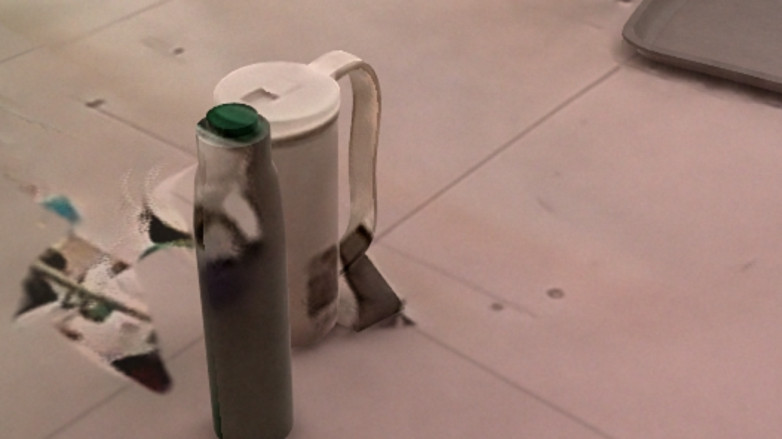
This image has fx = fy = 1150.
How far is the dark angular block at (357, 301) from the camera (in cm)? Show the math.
Physical size ≈ 5.8 cm
Endpoints: (338, 316), (385, 280)
Apparent size = √((385 - 338)² + (316 - 280)²) = 59 px
Distance = focal length · physical size / apparent size = 1150 · 5.8 / 59 = 113.1 cm
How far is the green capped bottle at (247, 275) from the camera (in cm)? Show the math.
Physical size ≈ 6.6 cm
Endpoints: (198, 281), (287, 272)
Apparent size = √((287 - 198)² + (281 - 272)²) = 89 px
Distance = focal length · physical size / apparent size = 1150 · 6.6 / 89 = 85.3 cm
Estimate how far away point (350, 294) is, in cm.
108.0
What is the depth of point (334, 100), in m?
0.934
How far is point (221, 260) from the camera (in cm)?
82.9
